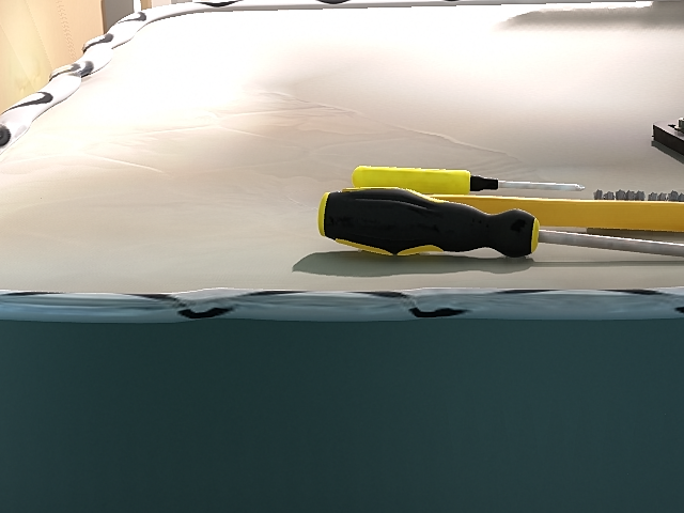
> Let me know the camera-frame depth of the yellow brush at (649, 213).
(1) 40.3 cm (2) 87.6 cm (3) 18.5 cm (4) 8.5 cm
(2)
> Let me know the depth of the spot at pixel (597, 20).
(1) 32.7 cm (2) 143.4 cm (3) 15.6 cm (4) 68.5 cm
(2)
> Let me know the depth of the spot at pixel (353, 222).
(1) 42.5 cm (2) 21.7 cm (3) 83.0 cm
(3)
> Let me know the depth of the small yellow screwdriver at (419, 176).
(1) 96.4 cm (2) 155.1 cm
(1)
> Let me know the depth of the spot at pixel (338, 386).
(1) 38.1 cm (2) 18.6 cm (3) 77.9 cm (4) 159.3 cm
(3)
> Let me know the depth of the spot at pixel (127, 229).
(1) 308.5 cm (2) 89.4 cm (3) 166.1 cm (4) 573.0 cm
(2)
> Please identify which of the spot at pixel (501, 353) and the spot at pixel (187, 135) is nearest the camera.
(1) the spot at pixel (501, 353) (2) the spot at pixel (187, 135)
(1)
